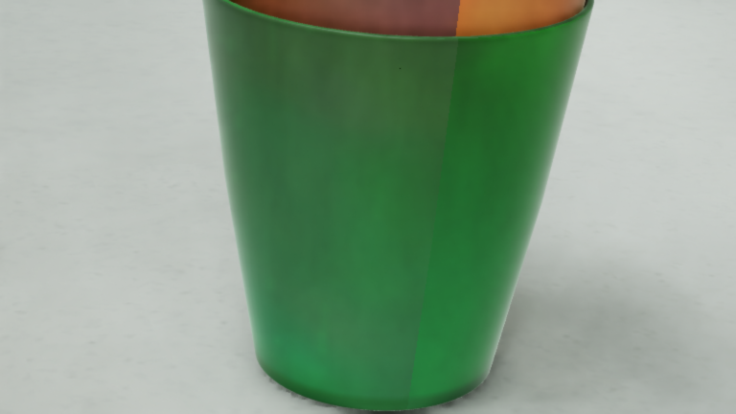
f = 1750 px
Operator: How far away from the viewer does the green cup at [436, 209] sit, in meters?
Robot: About 0.330 m
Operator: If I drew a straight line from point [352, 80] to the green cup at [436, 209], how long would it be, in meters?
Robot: About 0.031 m
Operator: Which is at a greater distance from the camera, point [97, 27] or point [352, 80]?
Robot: Point [97, 27]
